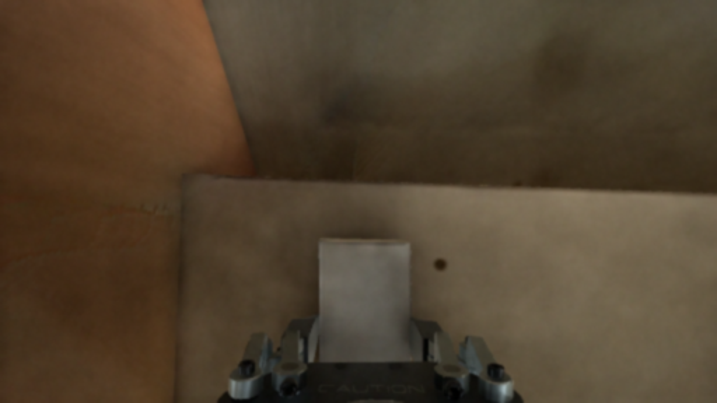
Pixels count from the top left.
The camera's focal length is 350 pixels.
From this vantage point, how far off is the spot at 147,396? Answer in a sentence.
The distance from the camera to the spot at 147,396 comes out to 22.2 cm.
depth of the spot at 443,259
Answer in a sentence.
The spot at 443,259 lies at roughly 23.4 cm from the camera.
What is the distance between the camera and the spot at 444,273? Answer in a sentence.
The spot at 444,273 appears at a camera distance of 23.4 cm.
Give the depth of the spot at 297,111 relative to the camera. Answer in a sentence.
The range from the camera to the spot at 297,111 is 32.7 cm.
